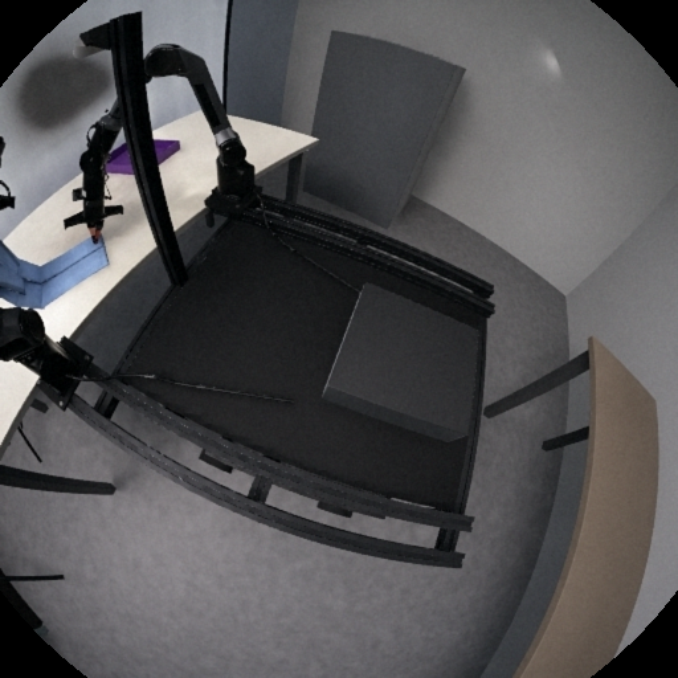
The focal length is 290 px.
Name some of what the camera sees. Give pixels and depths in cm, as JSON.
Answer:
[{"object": "shirt", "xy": [44, 289], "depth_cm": 44.5}]

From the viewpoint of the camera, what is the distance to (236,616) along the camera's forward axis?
730mm

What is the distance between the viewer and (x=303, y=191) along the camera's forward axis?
6.417 ft

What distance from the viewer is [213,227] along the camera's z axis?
163.0cm

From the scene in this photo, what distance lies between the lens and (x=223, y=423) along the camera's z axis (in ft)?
1.471

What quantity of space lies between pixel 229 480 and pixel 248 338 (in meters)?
0.795

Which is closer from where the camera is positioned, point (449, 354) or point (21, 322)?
point (21, 322)

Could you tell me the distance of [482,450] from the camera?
1.279 metres

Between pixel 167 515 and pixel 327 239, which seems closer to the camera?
pixel 327 239

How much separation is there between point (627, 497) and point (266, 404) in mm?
1099

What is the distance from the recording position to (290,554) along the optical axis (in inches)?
36.21

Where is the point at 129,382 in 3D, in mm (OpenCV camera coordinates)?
(-390, 80, 438)

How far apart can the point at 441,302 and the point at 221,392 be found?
1.731 feet

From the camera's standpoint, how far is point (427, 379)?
0.484m

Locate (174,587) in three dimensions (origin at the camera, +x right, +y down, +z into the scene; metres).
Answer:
(-0.666, 1.003, 0.731)

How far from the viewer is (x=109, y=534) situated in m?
0.756

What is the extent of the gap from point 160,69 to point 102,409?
0.631 m

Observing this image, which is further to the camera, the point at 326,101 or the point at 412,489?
the point at 326,101
